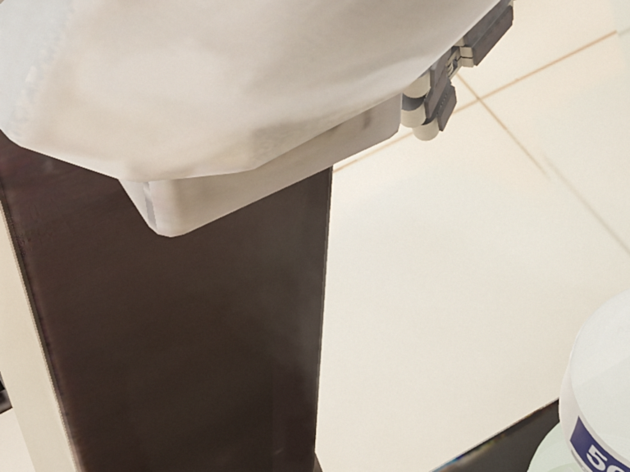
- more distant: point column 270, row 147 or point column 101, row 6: point column 270, row 147
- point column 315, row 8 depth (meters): 0.247
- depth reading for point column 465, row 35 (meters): 0.709
